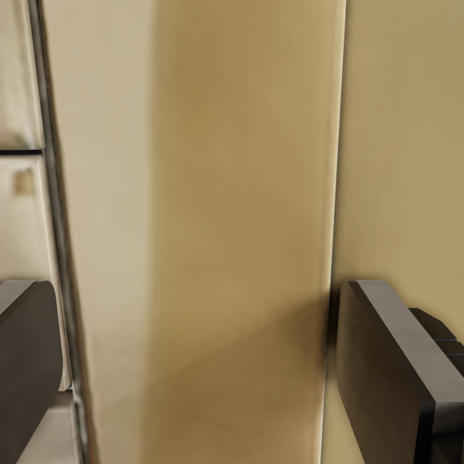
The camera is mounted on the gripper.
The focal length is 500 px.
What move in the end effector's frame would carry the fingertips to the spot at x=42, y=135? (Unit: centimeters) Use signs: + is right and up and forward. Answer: [-2.6, 3.5, 0.8]
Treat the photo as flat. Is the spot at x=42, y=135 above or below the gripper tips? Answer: above
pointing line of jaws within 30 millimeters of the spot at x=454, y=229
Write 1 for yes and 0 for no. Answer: 0
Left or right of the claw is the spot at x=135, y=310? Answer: left
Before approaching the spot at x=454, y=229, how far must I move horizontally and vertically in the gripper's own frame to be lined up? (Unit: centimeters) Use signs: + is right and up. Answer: [4.6, 1.8]
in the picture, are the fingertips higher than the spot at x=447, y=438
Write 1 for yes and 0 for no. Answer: 1
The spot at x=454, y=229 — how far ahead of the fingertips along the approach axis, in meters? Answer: 0.007
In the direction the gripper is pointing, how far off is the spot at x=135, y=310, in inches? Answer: 0.2
